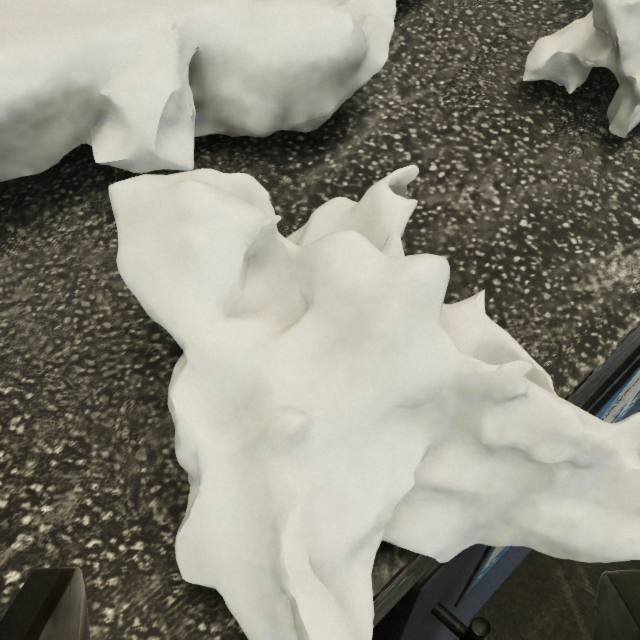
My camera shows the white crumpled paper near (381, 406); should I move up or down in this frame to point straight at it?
up

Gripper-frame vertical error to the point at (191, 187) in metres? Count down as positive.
-0.059

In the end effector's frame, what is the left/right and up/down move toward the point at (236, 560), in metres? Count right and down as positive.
(-0.022, 0.019)

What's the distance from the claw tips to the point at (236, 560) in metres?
0.047

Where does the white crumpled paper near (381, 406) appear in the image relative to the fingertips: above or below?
above

